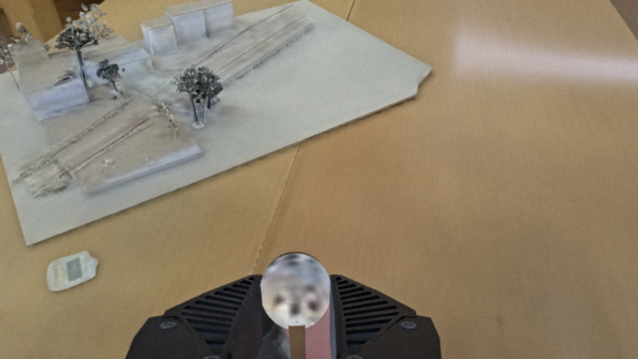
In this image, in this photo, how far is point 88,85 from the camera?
0.63 meters

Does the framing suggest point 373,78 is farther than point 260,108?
Yes

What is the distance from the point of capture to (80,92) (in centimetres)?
57.1

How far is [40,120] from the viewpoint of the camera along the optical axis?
0.57 metres

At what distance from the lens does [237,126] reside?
56.0cm

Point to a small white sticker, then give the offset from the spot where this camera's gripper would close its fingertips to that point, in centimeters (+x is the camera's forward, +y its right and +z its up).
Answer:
[84, 271], offset (21.5, -18.6, -2.6)

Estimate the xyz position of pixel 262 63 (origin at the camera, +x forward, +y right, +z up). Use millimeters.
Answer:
(677, -78, 161)

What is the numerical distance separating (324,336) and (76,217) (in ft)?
0.95

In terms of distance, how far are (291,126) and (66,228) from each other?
0.826 feet

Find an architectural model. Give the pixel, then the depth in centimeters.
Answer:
(272, 71), 65.9 centimeters

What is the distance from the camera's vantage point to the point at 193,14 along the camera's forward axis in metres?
0.71

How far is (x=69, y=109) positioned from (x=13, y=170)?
0.10 m

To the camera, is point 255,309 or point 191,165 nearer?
point 255,309

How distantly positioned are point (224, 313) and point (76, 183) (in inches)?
15.60

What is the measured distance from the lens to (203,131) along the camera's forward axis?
552 millimetres

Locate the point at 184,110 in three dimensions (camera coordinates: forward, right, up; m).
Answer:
(0.577, -0.158, 0.081)

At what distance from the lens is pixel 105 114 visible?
0.56 metres

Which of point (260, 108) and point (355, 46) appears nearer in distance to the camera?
point (260, 108)

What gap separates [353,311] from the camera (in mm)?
153
